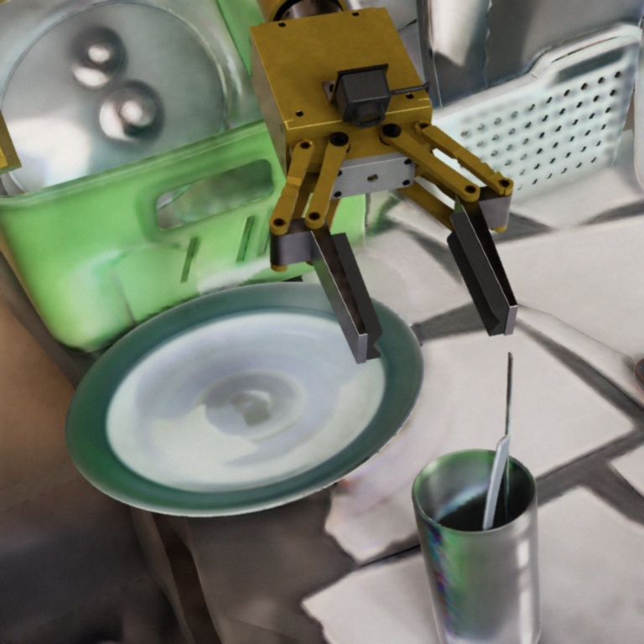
> Checking: how far is the surface at (28, 82) from the white plastic basket located at (572, 72)? Use millimeters. Leave out the unit.
464
> i need the depth for the spoon located at (508, 419)
Use millimeters. Leave out the unit.
665
> Is the green rimmed plate located at (245, 422) less than 2000 mm from the camera? Reply YES or NO.
YES
> What's the z-distance of the surface at (75, 131) from the camera? Use millimeters. Leave out the unit.
1128
> Under 1900 mm from the camera, the white plastic basket located at (572, 72)? Reply YES or NO.
YES
> What distance separates the surface at (19, 92) from the camera? Use millimeters. Leave out the unit.
1127
> For this image, determine the depth of the surface at (28, 82). Use millimeters. Leave out the unit.
1130
